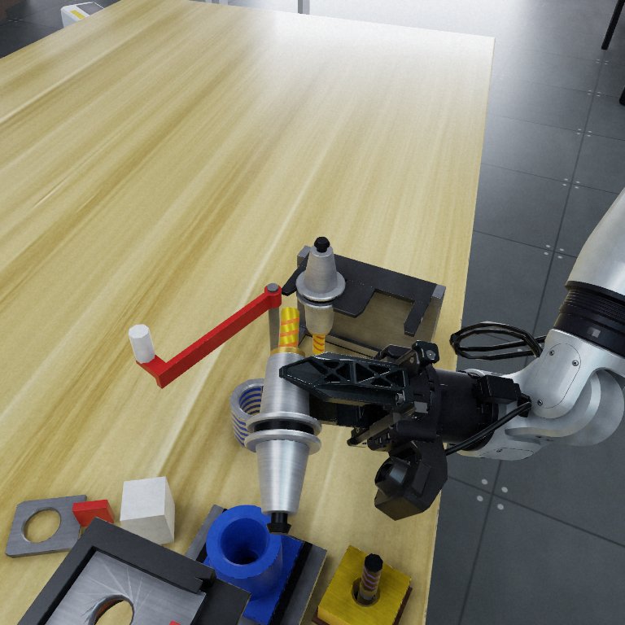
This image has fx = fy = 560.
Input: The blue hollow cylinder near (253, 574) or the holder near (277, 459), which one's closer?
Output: The holder.
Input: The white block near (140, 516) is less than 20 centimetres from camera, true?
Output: No.
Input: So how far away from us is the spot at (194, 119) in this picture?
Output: ~97 centimetres.
